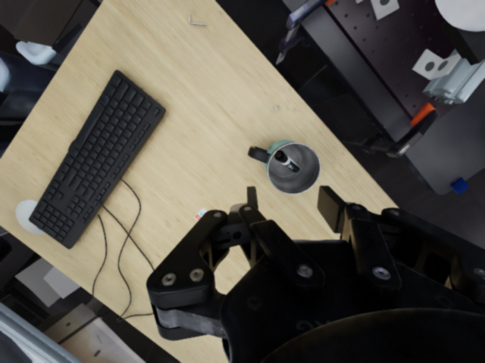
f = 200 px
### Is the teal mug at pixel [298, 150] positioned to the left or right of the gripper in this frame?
right

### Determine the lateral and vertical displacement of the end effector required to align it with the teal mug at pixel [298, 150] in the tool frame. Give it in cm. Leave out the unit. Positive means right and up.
(+7.7, -1.8)

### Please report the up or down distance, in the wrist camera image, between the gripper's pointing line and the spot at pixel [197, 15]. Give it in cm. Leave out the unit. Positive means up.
+23.8

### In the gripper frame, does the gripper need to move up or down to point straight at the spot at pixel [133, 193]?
down

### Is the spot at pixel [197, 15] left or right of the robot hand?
left

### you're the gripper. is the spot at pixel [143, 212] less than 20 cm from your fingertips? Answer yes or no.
No.

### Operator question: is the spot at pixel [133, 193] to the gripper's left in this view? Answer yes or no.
Yes.

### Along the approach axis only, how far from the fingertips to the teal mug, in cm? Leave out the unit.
27.0

